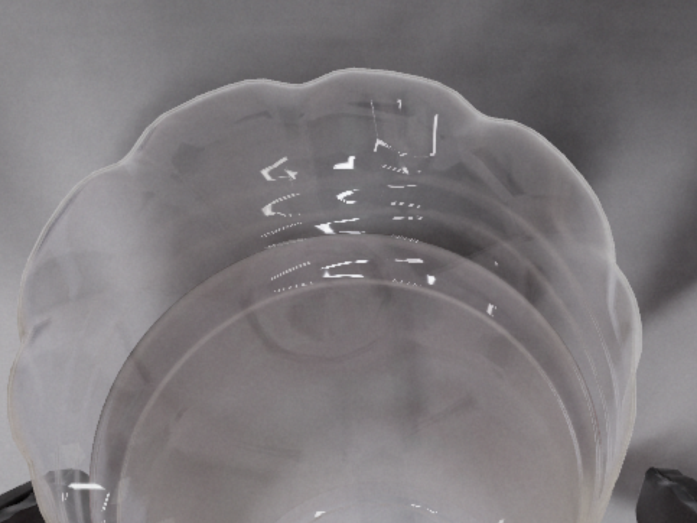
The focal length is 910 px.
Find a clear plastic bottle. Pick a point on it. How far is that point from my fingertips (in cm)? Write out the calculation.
Where the fingertips would meet: at (364, 450), depth ≈ 13.8 cm
Clear plastic bottle: at (296, 395), depth ≈ 8.1 cm
Ahead = object depth - fingertip depth = 8.1 - 13.8 = -5.7 cm
Right of the fingertips ≈ -0.3 cm
Down from the fingertips ≈ -2.0 cm
Straight-line distance = √(ahead² + right² + down²) = √((-5.7)² + (-0.3)² + (-2.0)²) = 6.0 cm
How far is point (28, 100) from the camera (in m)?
0.115
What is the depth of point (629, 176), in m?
0.125
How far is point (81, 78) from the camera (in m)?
0.112
